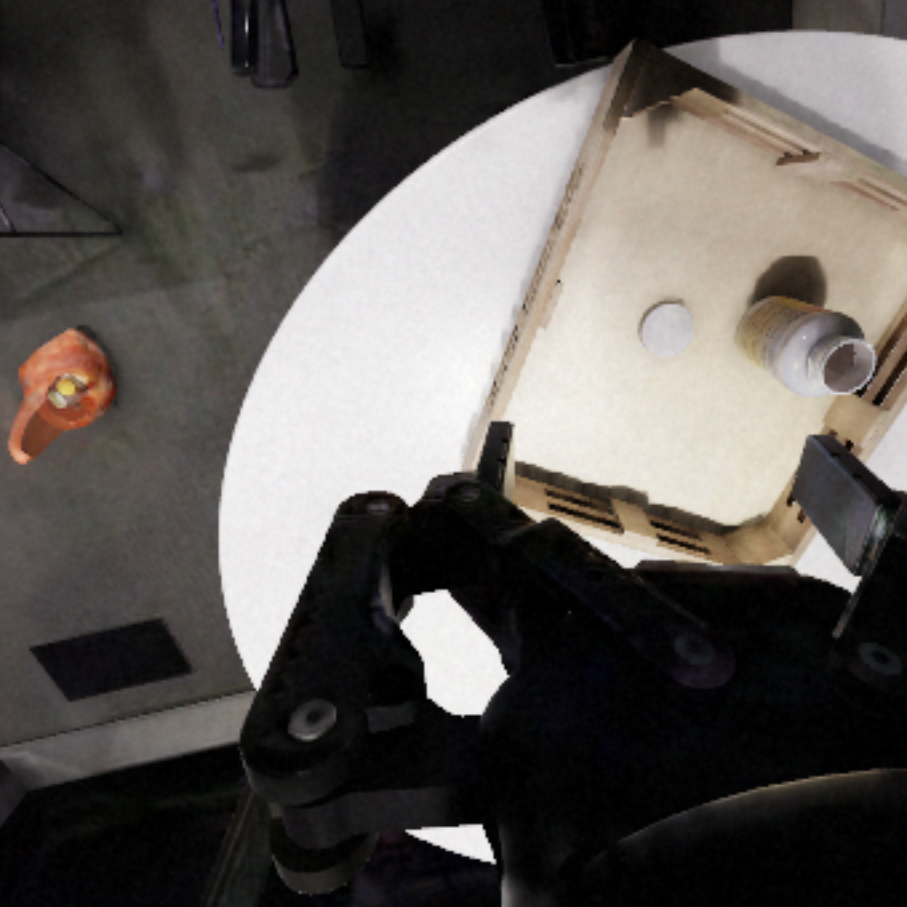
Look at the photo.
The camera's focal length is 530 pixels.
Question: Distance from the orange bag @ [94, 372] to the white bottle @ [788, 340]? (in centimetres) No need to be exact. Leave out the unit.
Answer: 159

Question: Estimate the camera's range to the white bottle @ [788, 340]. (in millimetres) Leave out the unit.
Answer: 331

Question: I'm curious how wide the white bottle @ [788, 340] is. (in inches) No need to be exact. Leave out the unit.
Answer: 2

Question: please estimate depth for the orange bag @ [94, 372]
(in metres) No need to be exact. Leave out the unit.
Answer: 1.31

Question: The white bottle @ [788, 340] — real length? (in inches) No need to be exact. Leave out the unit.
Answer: 4

